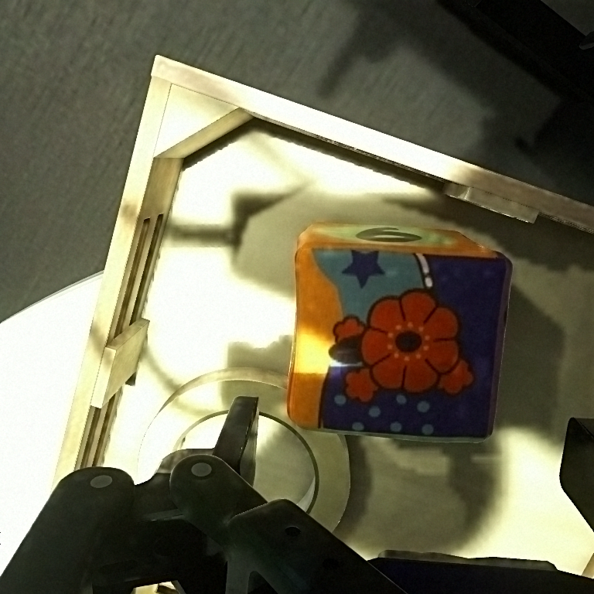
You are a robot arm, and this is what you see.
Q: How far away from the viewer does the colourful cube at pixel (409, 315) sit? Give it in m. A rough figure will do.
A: ~0.20m
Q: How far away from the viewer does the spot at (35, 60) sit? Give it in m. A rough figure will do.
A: ~0.96m
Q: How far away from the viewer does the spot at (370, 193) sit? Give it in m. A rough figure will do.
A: ~0.27m
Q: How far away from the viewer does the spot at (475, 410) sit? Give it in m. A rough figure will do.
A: ~0.21m
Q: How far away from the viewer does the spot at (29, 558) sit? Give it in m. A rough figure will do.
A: ~0.08m
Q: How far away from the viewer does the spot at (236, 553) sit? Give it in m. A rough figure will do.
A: ~0.09m
